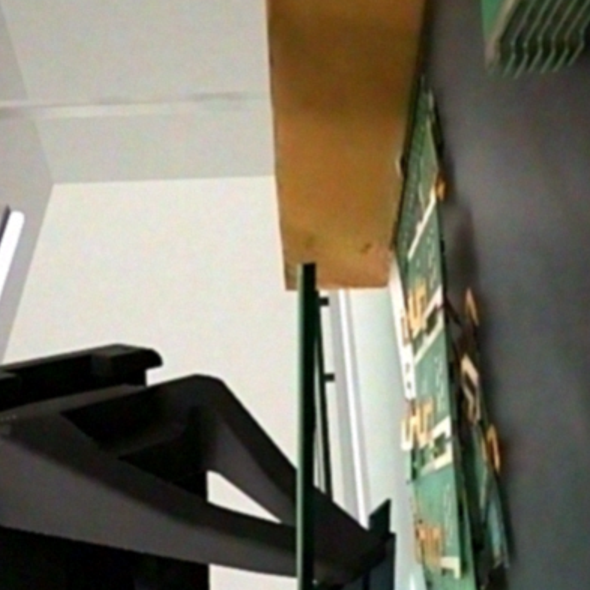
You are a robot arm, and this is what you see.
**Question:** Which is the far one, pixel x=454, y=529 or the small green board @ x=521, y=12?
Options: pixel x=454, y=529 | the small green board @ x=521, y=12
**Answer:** pixel x=454, y=529

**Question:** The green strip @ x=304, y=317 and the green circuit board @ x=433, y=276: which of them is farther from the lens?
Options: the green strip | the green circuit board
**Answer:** the green circuit board

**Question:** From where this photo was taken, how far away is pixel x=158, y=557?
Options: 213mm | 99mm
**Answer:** 213mm

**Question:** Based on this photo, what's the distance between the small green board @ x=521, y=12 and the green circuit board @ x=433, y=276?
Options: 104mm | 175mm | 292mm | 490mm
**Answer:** 175mm

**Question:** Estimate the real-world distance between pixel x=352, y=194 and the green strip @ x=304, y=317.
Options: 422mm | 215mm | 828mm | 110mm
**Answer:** 422mm

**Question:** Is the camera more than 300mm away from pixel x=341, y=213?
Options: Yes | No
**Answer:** Yes

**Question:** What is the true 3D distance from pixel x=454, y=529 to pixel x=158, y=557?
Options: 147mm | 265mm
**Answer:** 147mm

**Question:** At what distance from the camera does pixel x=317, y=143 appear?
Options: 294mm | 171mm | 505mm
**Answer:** 505mm

